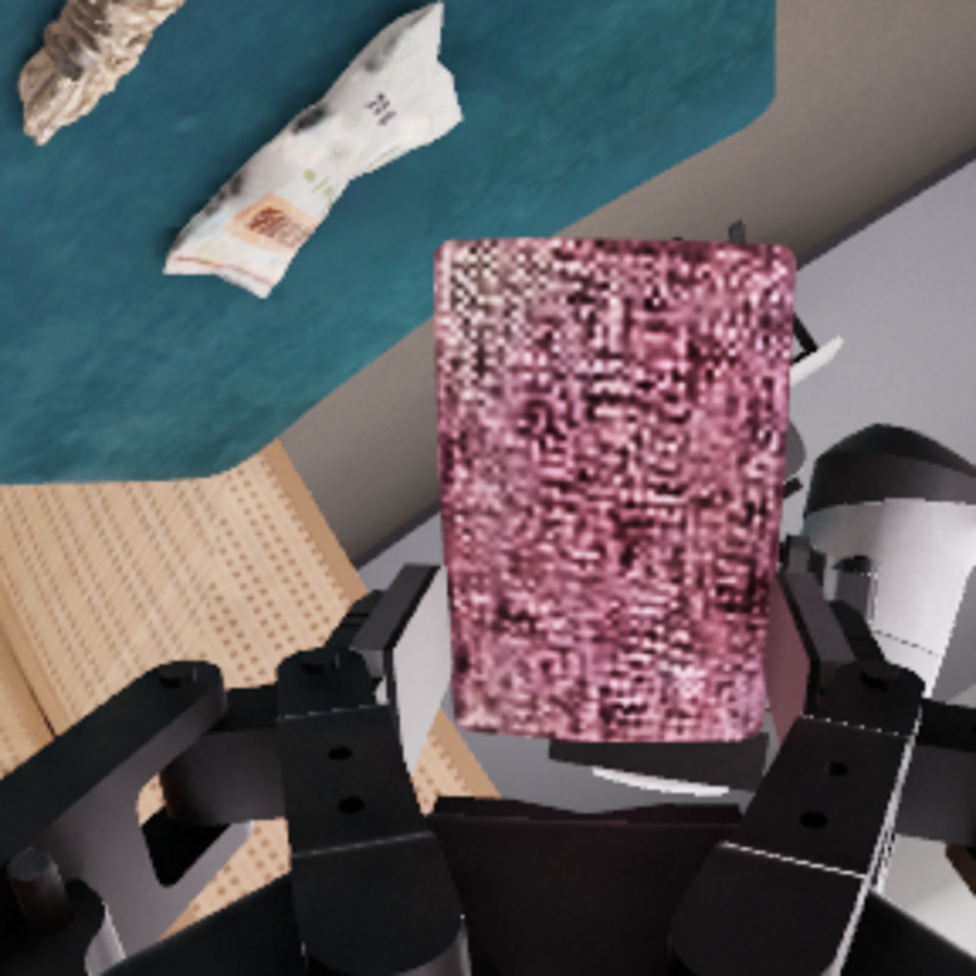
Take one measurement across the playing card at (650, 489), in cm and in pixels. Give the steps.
Physical span ≈ 5.7 cm
Edges: (440, 489), (782, 489)
Span in pixels = 782 - 440 = 342 px
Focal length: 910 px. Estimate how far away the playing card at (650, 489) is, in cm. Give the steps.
Depth = focal length × physical span / span in pixels = 910 × 5.7 / 342 = 15.2 cm
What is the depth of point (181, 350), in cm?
62.6
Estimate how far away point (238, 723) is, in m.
0.11
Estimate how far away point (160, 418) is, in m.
0.71
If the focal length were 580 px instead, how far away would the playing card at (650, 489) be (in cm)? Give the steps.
Depth = focal length × physical span / span in pixels = 580 × 5.7 / 342 = 9.7 cm
